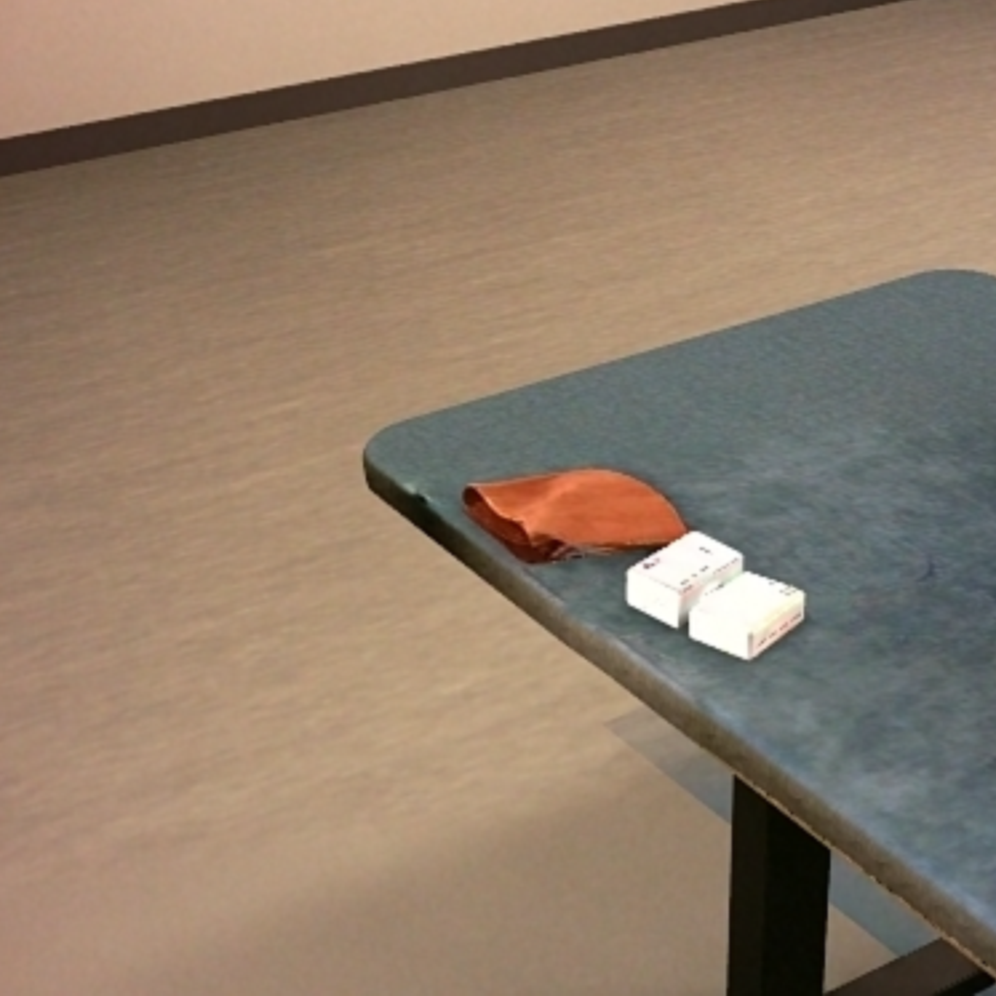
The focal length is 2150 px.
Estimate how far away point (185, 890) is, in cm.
244.2
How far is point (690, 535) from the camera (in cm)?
157.9
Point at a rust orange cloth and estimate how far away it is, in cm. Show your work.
Pixel: (599, 514)
Edges: (480, 527), (669, 503)
Span in pixels = √((669 − 480)² + (527 − 503)²) = 191 px
Physical span ≈ 14.6 cm
Distance = focal length × physical span ÷ span in pixels = 2150 × 14.6 ÷ 191 = 164.3 cm
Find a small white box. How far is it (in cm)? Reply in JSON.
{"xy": [738, 626], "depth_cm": 147.4}
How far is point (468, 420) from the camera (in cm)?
182.2
